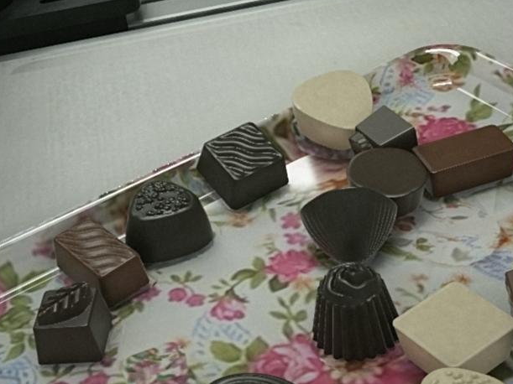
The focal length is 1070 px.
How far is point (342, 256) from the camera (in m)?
0.365
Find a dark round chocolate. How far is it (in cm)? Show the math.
Pixel: (358, 299)
Edge pixels: (355, 261), (355, 359)
Span in the image = 359 - 261 = 98 px
Physical span: about 3.0 cm
Depth = focal length * physical span / span in the image = 1070 * 3.0 / 98 = 32.8 cm
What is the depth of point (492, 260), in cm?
36.6
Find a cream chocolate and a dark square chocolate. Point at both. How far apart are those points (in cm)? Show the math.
Cream chocolate: pixel (337, 119), depth: about 41.9 cm
Dark square chocolate: pixel (251, 163), depth: about 40.7 cm
Gap across the image: about 3.8 cm
Depth gap = 41.9 - 40.7 = 1.2 cm
Distance = sqrt(gap across the image^2 + depth gap^2) = sqrt(3.8^2 + 1.2^2) = 4.0 cm
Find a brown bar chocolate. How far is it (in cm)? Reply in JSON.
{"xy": [92, 260], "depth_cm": 37.2}
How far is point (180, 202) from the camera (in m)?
0.386
